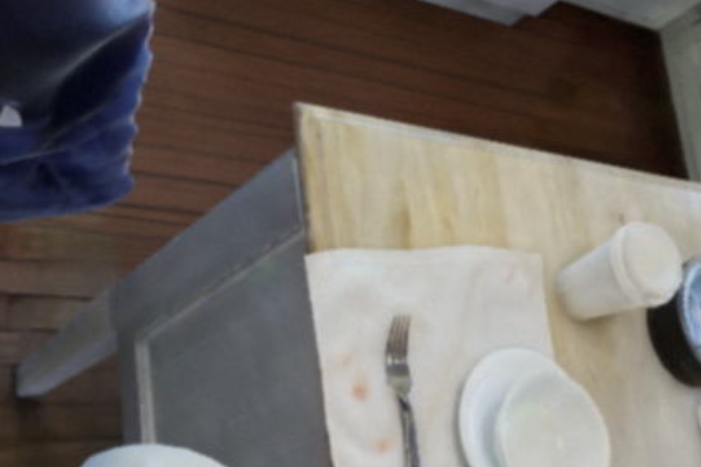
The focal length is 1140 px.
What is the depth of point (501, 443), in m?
1.05
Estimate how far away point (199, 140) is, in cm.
205.7
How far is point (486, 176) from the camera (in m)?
1.21
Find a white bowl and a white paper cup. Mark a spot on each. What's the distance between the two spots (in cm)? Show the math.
White bowl: at (548, 421), depth ≈ 114.5 cm
White paper cup: at (589, 278), depth ≈ 117.9 cm
Offset across the image ≈ 15.1 cm
Depth offset = 117.9 - 114.5 = 3.4 cm
Total distance = √(offset across the image² + depth offset²) = √(15.1² + 3.4²) = 15.5 cm
